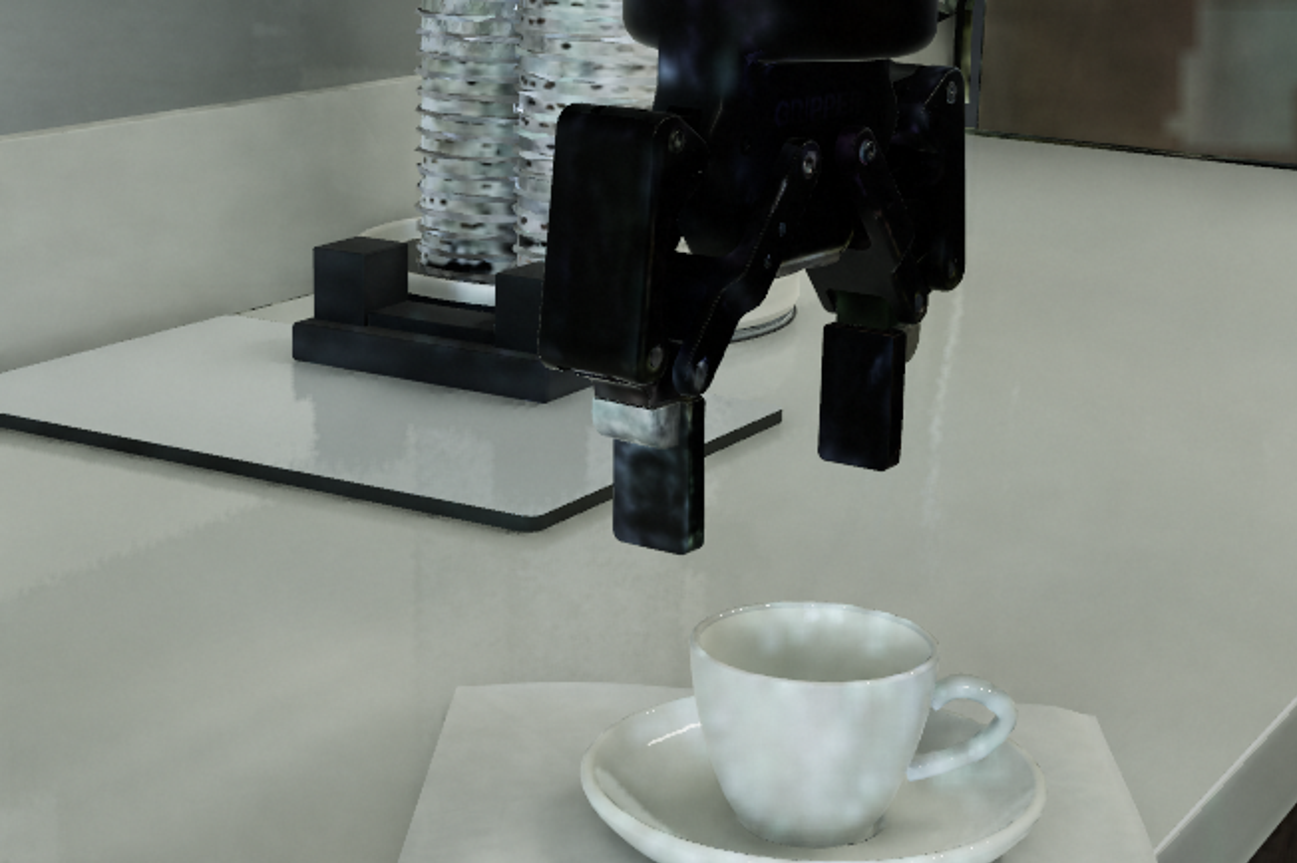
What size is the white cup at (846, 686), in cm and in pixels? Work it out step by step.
True size ≈ 6.6 cm
Endpoints: (716, 773), (928, 632)
Apparent size = √((928 - 716)² + (773 - 632)²) = 255 px
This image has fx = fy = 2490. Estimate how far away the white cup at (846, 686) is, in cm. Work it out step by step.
Depth = focal length · true size / apparent size = 2490 · 6.6 / 255 = 64.4 cm
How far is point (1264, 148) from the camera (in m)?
1.851
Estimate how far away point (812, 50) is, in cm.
55.7
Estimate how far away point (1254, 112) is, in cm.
184.8
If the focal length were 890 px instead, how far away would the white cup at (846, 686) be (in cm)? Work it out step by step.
Depth = focal length · true size / apparent size = 890 · 6.6 / 255 = 23.0 cm
